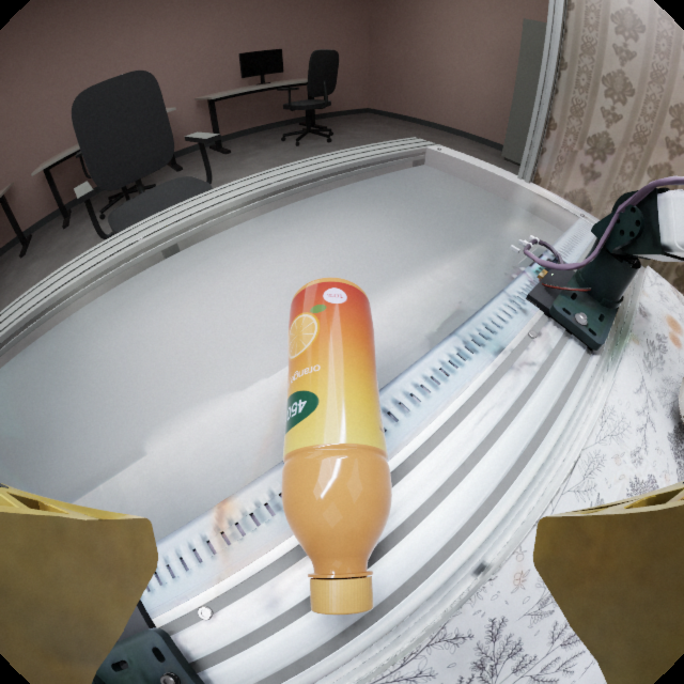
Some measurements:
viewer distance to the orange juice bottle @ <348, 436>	150 mm.
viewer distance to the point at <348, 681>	119 mm.
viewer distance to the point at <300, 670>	113 mm.
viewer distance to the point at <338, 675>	117 mm.
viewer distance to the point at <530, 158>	505 mm.
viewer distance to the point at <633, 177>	364 mm.
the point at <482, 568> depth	166 mm.
